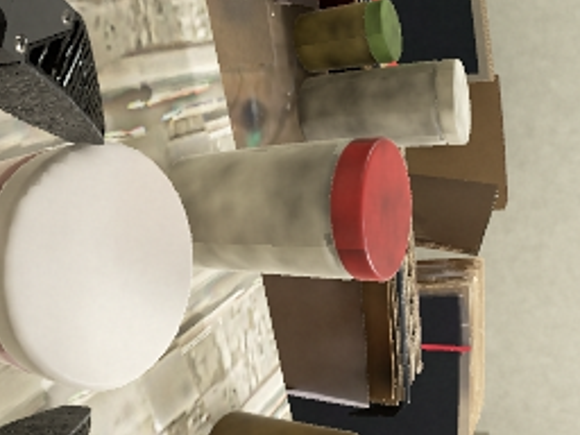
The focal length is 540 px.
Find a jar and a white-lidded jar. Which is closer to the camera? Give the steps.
Jar: pixel (418, 98), depth ~ 57.4 cm
White-lidded jar: pixel (78, 273), depth ~ 17.5 cm
Depths: 17.5 < 57.4
Answer: white-lidded jar
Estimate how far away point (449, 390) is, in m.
1.66
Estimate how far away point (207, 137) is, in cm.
44.4
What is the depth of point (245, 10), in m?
0.54
